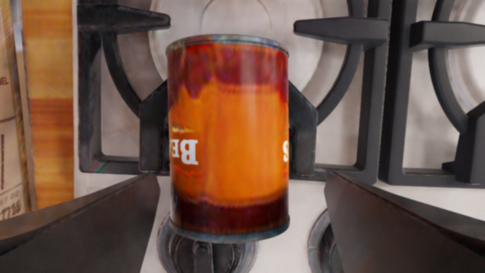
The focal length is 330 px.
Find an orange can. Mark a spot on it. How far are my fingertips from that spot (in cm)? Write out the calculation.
Where the fingertips would meet: pixel (242, 180), depth: about 12.0 cm
Orange can: pixel (245, 174), depth: about 10.1 cm
Forward = object depth - fingertip depth = 10.1 - 12.0 = -1.9 cm
Right of the fingertips: about 0.1 cm
Down from the fingertips: about -0.5 cm
Total distance = sqrt(forward^2 + right^2 + down^2) = sqrt((-1.9)^2 + 0.1^2 + (-0.5)^2) = 2.0 cm
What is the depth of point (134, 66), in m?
0.156
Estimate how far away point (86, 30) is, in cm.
13.8
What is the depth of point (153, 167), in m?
0.141
